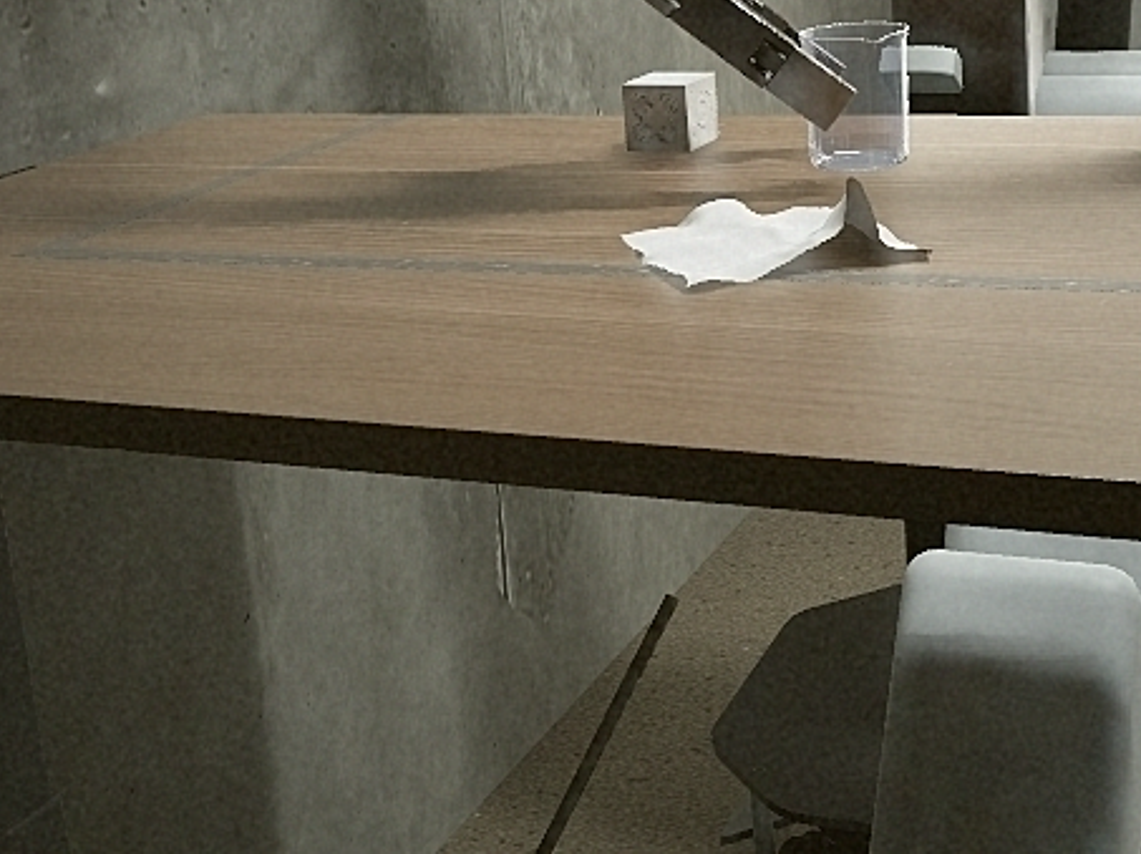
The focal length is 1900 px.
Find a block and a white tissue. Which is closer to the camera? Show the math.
Block: pixel (683, 117), depth ≈ 140.3 cm
White tissue: pixel (711, 230), depth ≈ 113.2 cm
Depths: 113.2 < 140.3
Closer: white tissue
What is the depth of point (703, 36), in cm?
123.3
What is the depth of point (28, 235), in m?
1.301
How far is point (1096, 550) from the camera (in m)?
1.649
